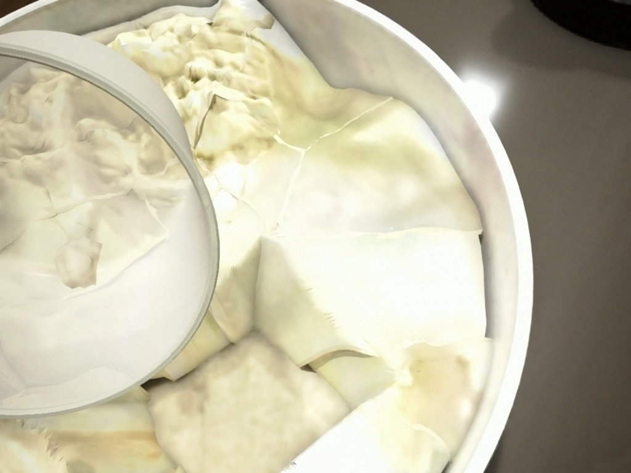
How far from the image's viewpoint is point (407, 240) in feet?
0.483

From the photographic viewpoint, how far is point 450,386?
0.128m

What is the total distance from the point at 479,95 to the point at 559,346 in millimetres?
95

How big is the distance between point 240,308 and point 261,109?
0.175 feet

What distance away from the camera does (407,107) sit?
0.160 meters

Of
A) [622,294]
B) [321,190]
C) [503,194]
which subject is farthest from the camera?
[622,294]

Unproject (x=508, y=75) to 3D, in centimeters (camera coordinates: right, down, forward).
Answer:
(7.1, -6.0, 22.5)

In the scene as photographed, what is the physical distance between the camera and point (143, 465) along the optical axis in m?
0.144

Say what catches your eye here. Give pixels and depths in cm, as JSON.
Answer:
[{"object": "powder", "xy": [245, 154], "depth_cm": 15.7}]

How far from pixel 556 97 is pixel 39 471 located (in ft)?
0.651

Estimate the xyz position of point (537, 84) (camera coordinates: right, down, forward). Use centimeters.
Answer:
(8.1, -5.5, 22.2)

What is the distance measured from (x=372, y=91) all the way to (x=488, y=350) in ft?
0.261

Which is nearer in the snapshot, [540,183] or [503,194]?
[503,194]

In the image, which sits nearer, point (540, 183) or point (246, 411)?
point (246, 411)

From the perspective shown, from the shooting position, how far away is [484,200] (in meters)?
0.141

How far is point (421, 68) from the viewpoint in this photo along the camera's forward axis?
147 mm

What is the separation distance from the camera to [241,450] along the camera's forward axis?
0.503 ft

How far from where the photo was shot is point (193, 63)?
0.523 feet
